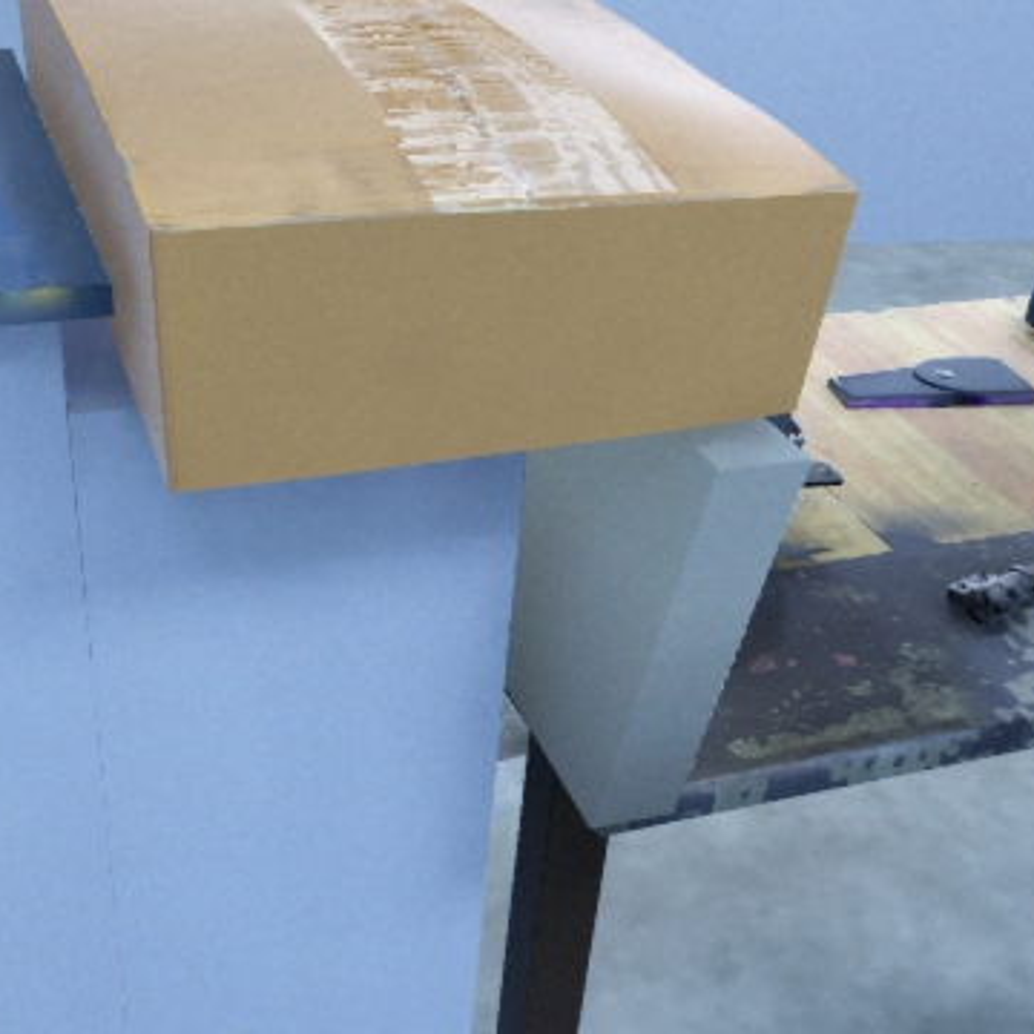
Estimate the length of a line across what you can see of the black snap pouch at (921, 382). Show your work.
Actual size ≈ 14.2 cm
Endpoints: (827, 384), (1025, 380)
Size in the image = √((1025 - 827)² + (384 - 380)²) = 198 px
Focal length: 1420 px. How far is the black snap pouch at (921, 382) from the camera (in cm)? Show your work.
Depth = focal length × actual size / size in the image = 1420 × 14.2 / 198 = 101.8 cm
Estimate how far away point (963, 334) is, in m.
1.10
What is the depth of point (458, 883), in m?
0.69
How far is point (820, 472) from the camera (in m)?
0.79
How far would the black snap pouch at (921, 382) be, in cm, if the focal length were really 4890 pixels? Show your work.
Depth = focal length × actual size / size in the image = 4890 × 14.2 / 198 = 350.7 cm
